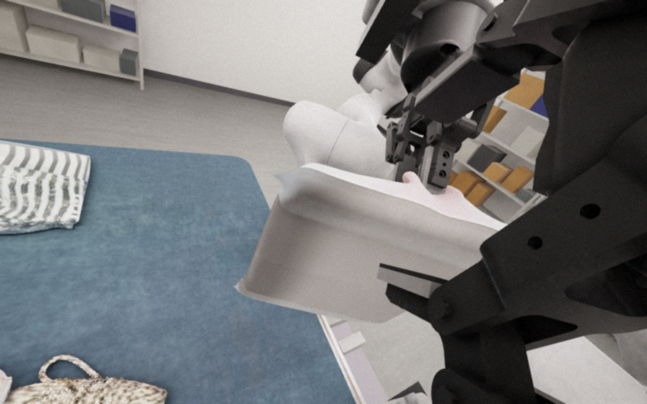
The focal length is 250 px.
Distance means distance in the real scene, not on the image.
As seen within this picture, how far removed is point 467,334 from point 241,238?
27.23 inches

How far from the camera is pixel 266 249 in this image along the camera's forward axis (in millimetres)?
248

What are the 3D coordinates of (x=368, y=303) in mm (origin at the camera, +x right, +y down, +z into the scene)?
(57, 129, 318)

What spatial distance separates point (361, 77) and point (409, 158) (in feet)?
1.814

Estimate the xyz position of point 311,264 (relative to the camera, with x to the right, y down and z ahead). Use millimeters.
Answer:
(-13, 65, 260)

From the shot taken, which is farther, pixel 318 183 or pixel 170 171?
pixel 170 171

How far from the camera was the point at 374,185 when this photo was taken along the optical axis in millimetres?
163

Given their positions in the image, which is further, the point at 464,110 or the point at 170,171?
the point at 170,171

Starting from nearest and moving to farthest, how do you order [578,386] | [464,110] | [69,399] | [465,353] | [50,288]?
1. [465,353]
2. [464,110]
3. [578,386]
4. [69,399]
5. [50,288]

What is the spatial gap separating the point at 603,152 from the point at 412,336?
1.802 m

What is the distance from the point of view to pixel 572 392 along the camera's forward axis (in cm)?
20.2

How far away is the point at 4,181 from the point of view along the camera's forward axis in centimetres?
52.8

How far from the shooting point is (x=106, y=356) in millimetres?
405

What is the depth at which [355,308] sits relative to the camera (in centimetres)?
33.2

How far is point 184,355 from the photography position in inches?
17.54

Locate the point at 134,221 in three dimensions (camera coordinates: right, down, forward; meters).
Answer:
(-0.465, 0.047, 0.614)

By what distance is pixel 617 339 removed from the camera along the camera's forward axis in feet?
0.881

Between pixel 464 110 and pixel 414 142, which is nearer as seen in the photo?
pixel 464 110

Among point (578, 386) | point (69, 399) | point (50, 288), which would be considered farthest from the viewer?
point (50, 288)

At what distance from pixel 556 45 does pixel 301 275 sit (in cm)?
25.7

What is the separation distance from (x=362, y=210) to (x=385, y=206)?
1.5 cm

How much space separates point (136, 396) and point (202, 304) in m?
0.179

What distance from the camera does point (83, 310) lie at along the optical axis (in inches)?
17.34
